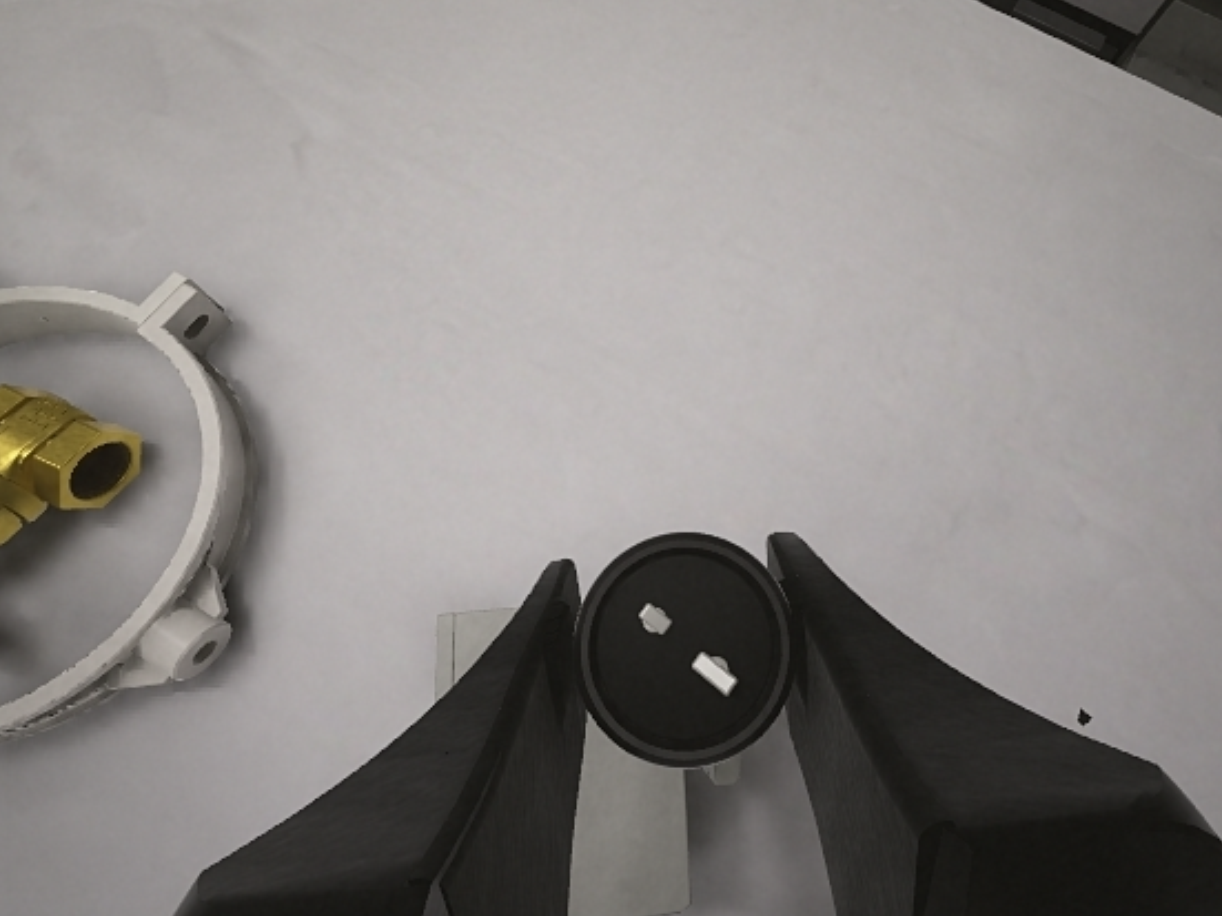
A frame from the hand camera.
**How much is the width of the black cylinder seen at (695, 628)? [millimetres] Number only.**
28

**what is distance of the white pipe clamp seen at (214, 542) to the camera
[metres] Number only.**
0.189

